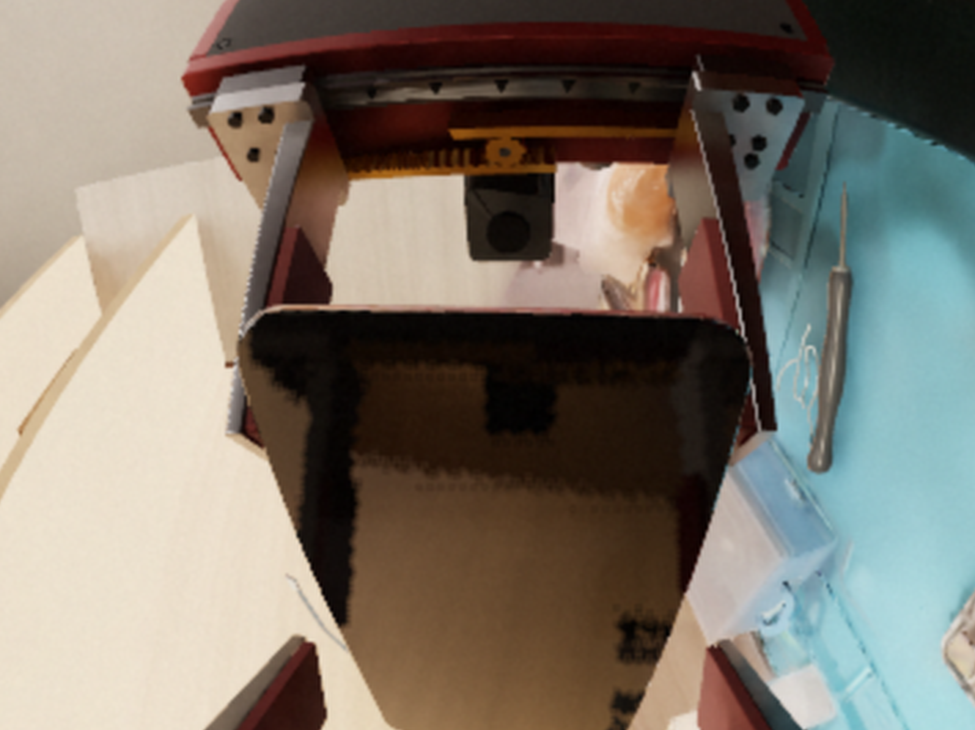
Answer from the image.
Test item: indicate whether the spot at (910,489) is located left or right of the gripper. right
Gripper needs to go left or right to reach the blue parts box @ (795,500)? right
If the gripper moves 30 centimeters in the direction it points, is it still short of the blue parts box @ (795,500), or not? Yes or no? No
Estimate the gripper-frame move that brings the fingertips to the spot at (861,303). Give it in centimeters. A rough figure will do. right 16, then up 10, then forward 12
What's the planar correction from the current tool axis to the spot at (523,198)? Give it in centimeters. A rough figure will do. right 0, then up 12
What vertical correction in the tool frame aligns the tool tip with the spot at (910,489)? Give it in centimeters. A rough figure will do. up 2
